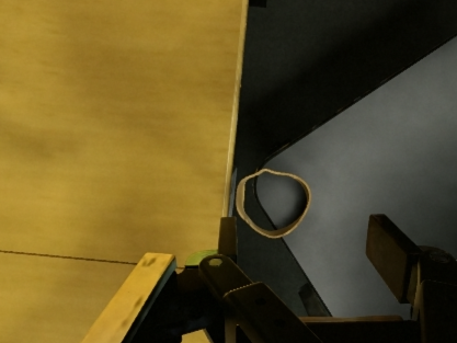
Query: Give me the width of the brown ring, please. In m, please. Use a full sentence.
Result: For the brown ring, the width is 0.042 metres.
Query: Distance of the brown ring from the lens? In m, please. Use a full sentence.
Result: Along the camera's viewing axis, the brown ring is 0.207 metres out.
